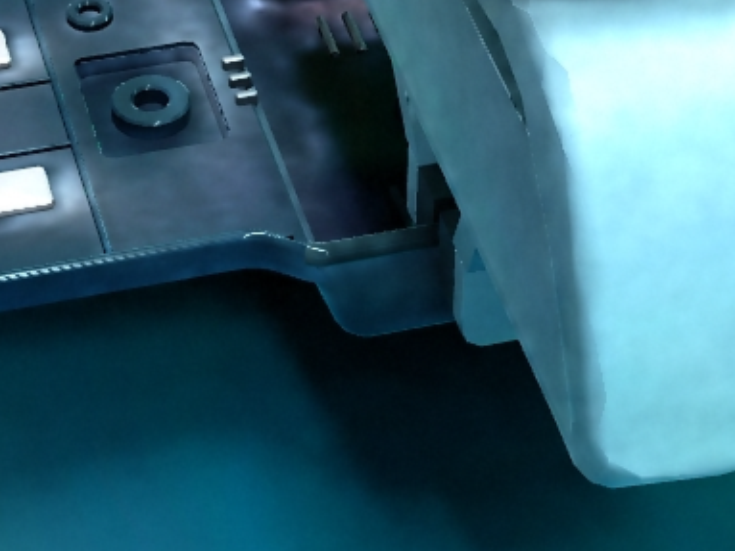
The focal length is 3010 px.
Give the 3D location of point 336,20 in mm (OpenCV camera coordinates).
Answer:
(-6, -47, 554)

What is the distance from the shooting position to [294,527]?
493 millimetres

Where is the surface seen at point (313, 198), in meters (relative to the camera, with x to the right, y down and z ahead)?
(-0.009, -0.013, 0.517)

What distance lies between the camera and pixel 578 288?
0.367 meters

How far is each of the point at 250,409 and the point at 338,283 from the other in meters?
0.037

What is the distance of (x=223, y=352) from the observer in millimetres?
524

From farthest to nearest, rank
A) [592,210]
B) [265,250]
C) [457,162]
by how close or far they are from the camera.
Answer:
[265,250] → [457,162] → [592,210]

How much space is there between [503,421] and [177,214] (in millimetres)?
67

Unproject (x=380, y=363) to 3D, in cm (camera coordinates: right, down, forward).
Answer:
(0.2, 1.5, 52.3)

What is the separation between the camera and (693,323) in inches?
14.67

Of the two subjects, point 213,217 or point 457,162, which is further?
point 213,217

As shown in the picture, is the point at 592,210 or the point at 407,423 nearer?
the point at 592,210

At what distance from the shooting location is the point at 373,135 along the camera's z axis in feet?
1.738

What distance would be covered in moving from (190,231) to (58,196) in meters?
0.024

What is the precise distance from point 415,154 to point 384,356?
4.7 cm

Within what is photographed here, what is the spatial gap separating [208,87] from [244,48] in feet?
0.091

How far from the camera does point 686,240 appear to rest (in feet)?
1.199

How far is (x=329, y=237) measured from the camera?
51.0 centimetres

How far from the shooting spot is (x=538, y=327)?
1.308 feet

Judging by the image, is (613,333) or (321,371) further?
(321,371)

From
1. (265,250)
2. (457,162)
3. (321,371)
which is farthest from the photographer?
(321,371)

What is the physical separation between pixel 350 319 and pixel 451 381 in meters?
0.032

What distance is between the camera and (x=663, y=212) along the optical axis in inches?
14.27
